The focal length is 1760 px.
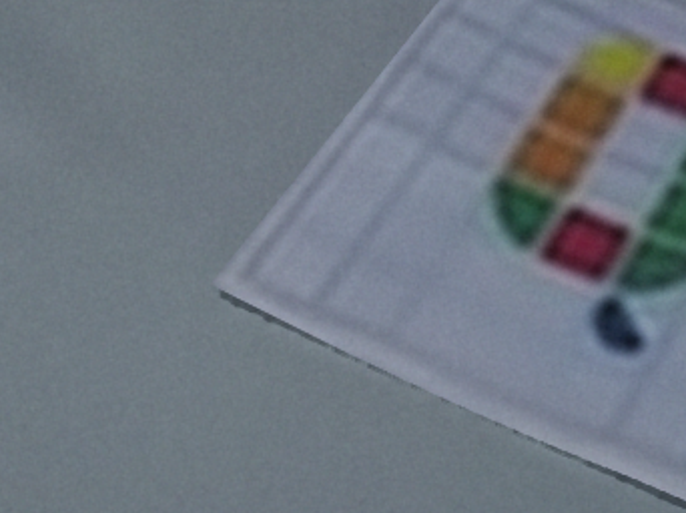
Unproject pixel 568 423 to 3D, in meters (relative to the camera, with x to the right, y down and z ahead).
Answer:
(0.028, 0.020, 0.214)

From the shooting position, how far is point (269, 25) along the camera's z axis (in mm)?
264

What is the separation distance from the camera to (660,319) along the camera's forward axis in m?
0.223

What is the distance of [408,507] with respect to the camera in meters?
0.210

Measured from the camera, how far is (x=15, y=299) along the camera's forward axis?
236 mm

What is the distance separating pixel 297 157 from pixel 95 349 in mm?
41

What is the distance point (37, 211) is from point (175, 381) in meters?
0.037

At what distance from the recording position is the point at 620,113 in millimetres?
246

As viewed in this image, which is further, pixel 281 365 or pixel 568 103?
pixel 568 103

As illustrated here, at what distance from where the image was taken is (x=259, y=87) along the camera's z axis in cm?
25.6

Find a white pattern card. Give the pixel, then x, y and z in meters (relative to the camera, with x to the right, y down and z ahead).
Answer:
(626,187), at (0.038, -0.009, 0.238)

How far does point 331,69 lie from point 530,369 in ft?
0.200

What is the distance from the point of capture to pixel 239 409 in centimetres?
22.1

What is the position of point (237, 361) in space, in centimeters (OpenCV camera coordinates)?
(-1.3, 1.3, 22.6)

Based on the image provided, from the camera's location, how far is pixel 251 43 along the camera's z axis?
26.2cm
